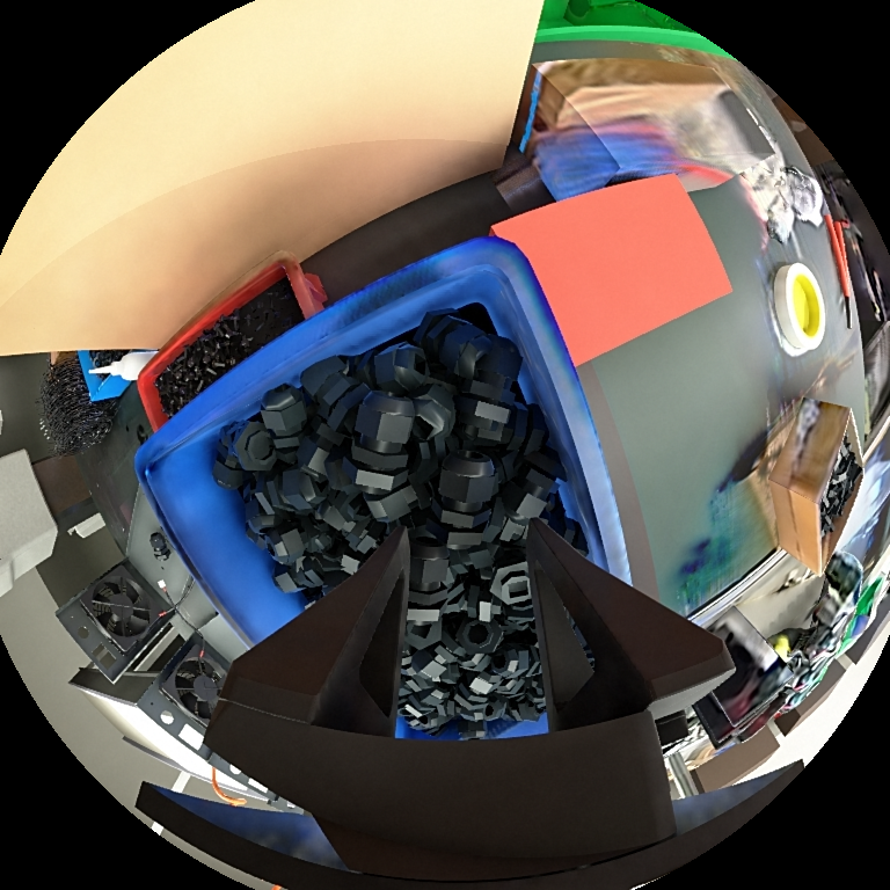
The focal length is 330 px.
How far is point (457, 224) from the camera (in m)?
0.22
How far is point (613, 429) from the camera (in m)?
0.25
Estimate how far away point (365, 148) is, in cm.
12.5
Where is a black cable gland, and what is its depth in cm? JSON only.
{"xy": [473, 478], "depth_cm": 10.7}
